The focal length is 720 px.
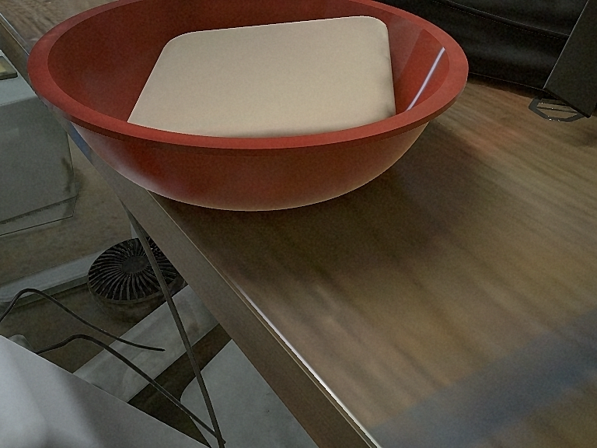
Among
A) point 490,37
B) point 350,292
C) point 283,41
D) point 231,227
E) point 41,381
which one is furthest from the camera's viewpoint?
point 41,381

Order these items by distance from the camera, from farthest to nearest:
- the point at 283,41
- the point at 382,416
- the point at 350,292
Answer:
the point at 283,41
the point at 350,292
the point at 382,416

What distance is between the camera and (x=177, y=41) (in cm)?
32.4

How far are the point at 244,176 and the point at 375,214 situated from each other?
62 mm

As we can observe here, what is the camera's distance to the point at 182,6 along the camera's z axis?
1.107 ft

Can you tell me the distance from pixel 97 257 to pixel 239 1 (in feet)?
4.220

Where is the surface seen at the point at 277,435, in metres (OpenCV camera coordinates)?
(-0.034, 0.350, 1.202)

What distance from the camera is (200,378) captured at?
2.190 ft

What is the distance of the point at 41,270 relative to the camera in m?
1.581

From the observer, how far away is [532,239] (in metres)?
0.259

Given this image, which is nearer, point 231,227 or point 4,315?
point 231,227

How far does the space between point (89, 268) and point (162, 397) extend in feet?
1.313

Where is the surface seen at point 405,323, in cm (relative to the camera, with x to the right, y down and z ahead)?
(3.2, 3.0, 22.0)

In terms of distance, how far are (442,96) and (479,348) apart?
0.289 ft

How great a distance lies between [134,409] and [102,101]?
0.752 m

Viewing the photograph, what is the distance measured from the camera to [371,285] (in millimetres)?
235

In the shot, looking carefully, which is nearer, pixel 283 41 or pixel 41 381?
pixel 283 41

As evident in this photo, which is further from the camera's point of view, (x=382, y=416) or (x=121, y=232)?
(x=121, y=232)

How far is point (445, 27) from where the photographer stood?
1.227 ft

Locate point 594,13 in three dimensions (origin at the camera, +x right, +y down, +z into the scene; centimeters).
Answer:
(13.6, -9.7, 33.3)

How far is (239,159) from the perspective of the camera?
223 mm

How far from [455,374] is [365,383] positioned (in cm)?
2.6

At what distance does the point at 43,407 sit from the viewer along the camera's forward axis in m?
0.732
